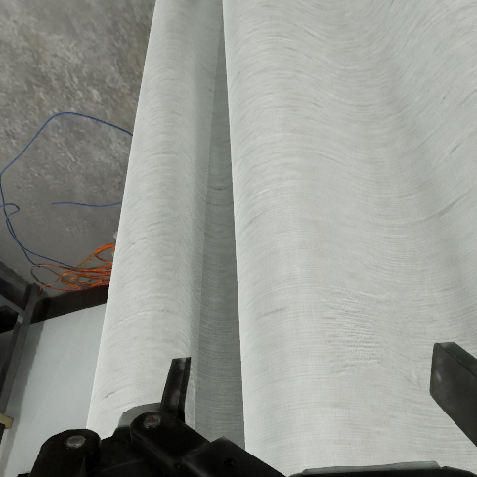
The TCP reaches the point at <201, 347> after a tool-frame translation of 48 millimeters left, 110 millimeters down and 254 millimeters forward.
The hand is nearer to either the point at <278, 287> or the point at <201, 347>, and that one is the point at <278, 287>.
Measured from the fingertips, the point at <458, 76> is 316 millimeters away.
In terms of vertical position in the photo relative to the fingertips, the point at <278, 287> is further up.
